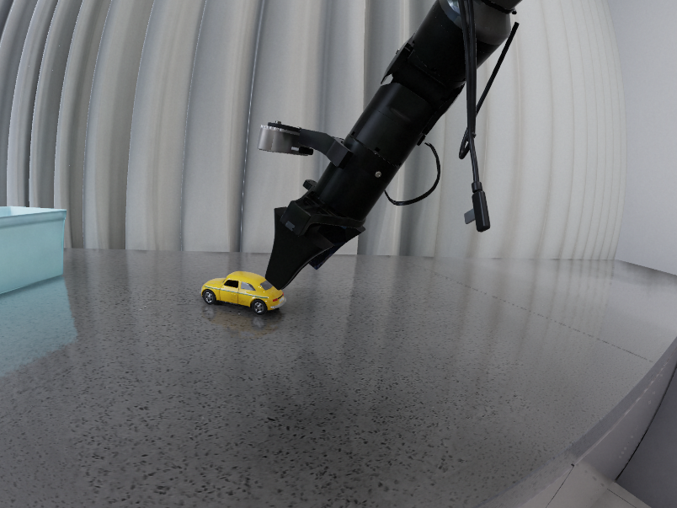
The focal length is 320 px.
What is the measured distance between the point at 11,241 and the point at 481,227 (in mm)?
510

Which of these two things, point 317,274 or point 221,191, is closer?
point 317,274

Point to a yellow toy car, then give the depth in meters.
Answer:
(229, 291), 0.356 meters

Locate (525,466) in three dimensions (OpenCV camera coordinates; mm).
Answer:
(114, 126, 142)

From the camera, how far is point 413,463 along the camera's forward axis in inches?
6.00

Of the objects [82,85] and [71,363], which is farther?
[82,85]

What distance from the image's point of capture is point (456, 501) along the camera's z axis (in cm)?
12.3

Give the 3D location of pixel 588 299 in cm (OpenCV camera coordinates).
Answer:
(52.1, 9.5, 52.9)

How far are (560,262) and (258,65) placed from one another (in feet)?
3.94

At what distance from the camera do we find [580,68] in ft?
3.33

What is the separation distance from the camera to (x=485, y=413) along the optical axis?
7.86 inches

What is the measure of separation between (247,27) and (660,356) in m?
1.01

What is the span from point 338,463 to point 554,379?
22.1 centimetres

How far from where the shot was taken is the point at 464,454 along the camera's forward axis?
0.16 meters

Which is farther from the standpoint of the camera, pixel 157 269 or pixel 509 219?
pixel 509 219

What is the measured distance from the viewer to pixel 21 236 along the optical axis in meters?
0.28

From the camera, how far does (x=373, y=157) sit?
0.855 feet

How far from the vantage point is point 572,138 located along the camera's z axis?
3.365 feet
